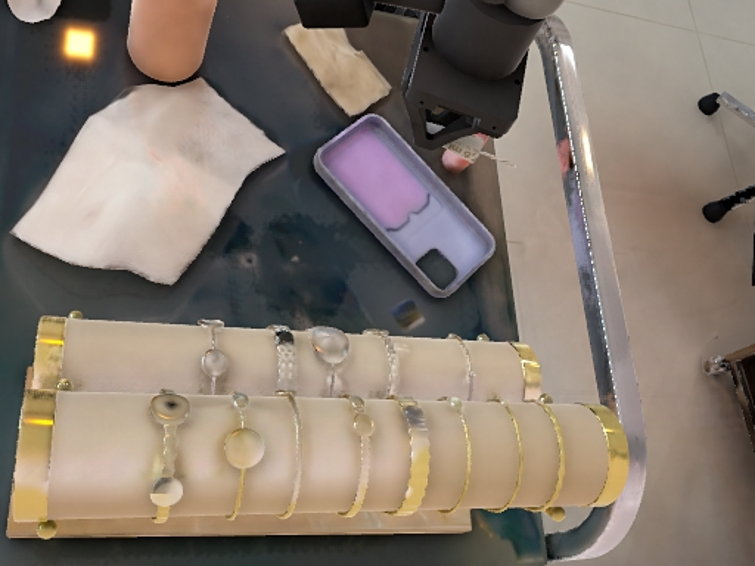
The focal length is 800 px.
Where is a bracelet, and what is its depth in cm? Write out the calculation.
Pixel: (165, 411)
Endpoints: (169, 388), (169, 509)
Span in pixels = 509 - 388 = 121 px
True span ~ 5.1 cm
Distance from the camera = focal length * true span / span in pixels = 800 * 5.1 / 121 = 33.7 cm
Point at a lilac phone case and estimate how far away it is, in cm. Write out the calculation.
Pixel: (388, 208)
Endpoints: (339, 134), (471, 275)
Span in pixels = sqrt((471 - 339)**2 + (275 - 134)**2) = 193 px
True span ~ 15.5 cm
Distance from the camera = focal length * true span / span in pixels = 800 * 15.5 / 193 = 64.2 cm
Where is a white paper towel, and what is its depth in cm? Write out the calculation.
Pixel: (143, 149)
Endpoints: (79, 132), (207, 240)
Span in pixels = sqrt((207 - 79)**2 + (240 - 132)**2) = 167 px
True span ~ 11.9 cm
Distance from the camera = focal length * true span / span in pixels = 800 * 11.9 / 167 = 57.0 cm
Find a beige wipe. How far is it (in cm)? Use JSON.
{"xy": [350, 80], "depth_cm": 66.0}
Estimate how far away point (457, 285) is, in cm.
61.8
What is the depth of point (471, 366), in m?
0.463
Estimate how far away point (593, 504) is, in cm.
41.0
